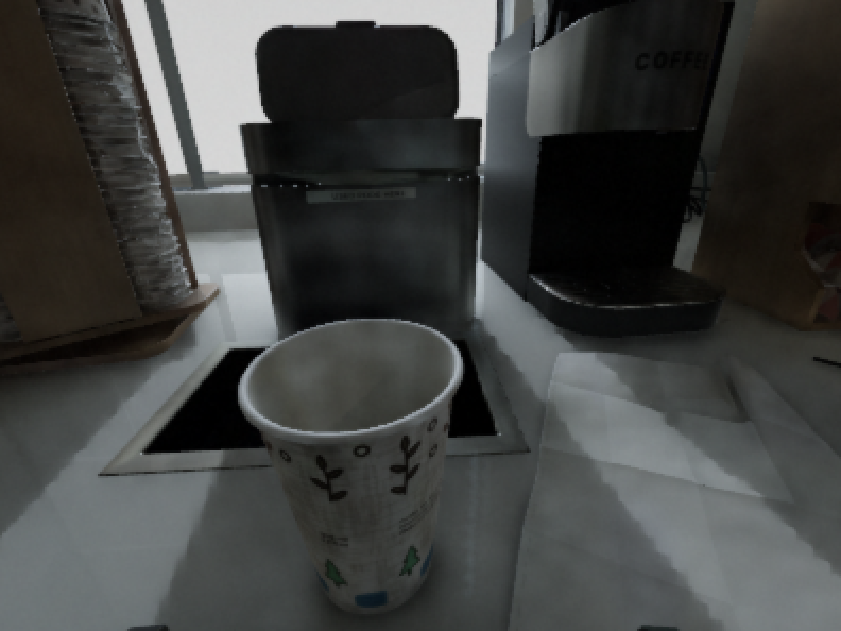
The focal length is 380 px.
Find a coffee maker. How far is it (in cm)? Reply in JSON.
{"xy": [595, 192], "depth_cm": 45.4}
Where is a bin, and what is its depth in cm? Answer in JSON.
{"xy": [396, 162], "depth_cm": 36.7}
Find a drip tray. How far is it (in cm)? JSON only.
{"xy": [599, 317], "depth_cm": 38.8}
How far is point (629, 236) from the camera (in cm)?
48.1
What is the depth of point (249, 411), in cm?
12.8
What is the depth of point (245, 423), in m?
0.444
